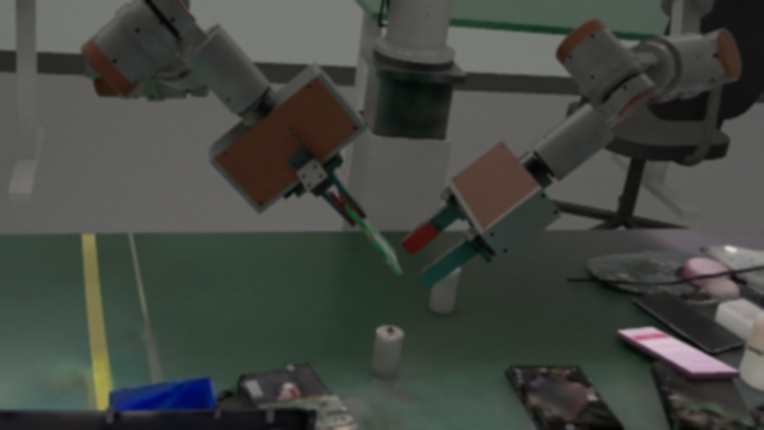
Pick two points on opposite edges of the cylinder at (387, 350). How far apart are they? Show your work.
Physical span ≈ 6.8 cm
Opposite edges: (383, 379), (391, 325)
Apparent span = √((391 − 383)² + (379 − 325)²) = 55 px
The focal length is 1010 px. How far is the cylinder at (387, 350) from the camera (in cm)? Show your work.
Depth = focal length × physical span ÷ apparent span = 1010 × 6.8 ÷ 55 = 124.9 cm
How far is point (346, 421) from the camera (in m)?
1.10
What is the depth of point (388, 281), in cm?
149.1
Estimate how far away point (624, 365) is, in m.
1.35
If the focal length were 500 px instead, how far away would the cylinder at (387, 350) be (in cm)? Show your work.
Depth = focal length × physical span ÷ apparent span = 500 × 6.8 ÷ 55 = 61.8 cm
